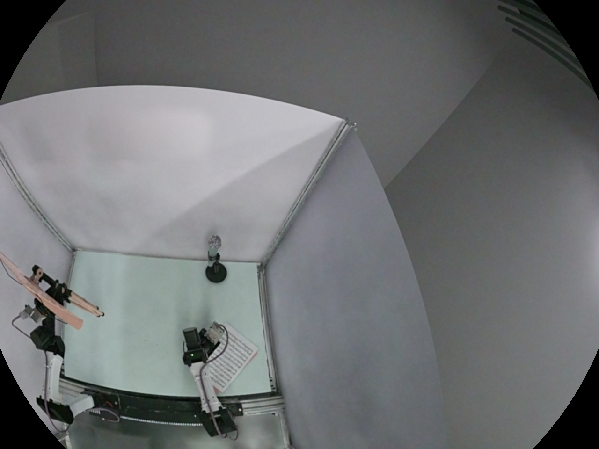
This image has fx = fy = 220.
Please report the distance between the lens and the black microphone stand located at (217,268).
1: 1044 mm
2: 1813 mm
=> 1
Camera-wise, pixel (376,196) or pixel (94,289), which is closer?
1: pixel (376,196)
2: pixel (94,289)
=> 1
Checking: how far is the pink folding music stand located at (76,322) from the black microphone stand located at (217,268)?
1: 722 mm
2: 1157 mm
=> 1
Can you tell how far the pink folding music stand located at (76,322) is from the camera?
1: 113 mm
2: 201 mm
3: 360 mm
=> 3
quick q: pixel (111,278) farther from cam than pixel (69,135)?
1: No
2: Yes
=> 2
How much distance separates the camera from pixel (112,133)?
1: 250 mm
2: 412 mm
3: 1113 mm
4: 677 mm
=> 2
